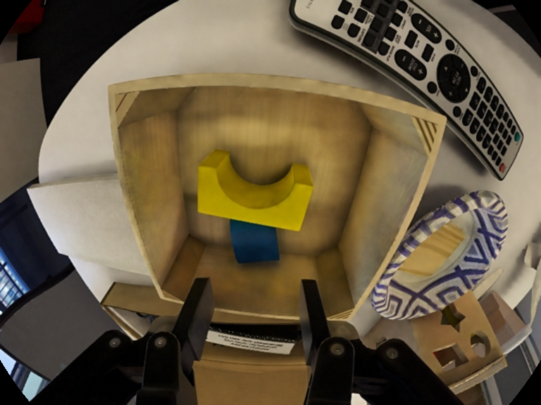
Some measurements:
[INFO] camera proximity the point at [179, 116] vs the point at [390, 49]: point at [390, 49]
[INFO] distance camera to the yellow block seen at [250, 207] (cm): 11.6
[INFO] sensor-to-remote control seen at [452, 84] distance (cm): 7.9
